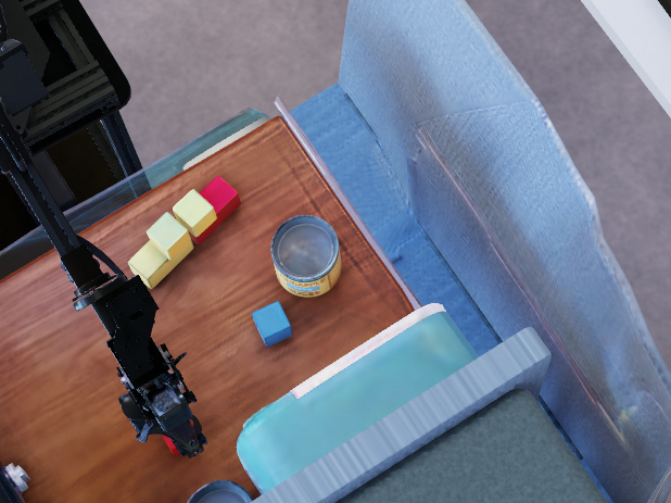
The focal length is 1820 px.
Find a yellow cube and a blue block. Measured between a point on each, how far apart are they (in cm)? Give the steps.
Yellow cube: at (168, 230), depth ≈ 175.2 cm
Blue block: at (278, 322), depth ≈ 175.2 cm
Difference across the image ≈ 13.7 cm
Depth difference = 175.2 - 175.2 = 0.0 cm
Distance = √(difference across the image² + depth difference²) = √(13.7² + 0.0²) = 13.7 cm
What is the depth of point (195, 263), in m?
1.803
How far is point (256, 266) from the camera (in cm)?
180.1
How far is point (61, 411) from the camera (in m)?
1.759
